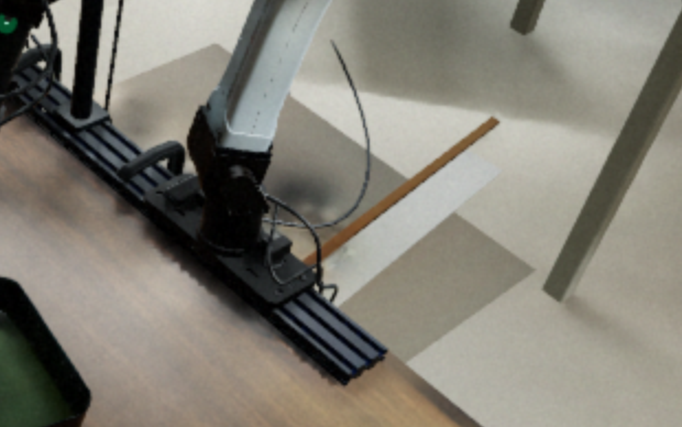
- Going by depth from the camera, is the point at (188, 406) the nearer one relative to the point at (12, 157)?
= Yes
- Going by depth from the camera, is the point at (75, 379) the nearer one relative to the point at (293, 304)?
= Yes
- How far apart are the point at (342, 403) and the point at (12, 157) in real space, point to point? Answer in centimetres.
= 46.6
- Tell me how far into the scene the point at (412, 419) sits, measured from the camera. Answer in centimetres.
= 117.1
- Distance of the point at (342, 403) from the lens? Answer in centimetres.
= 116.6
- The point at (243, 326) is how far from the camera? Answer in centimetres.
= 121.5
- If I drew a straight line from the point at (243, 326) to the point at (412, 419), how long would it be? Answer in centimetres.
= 18.9
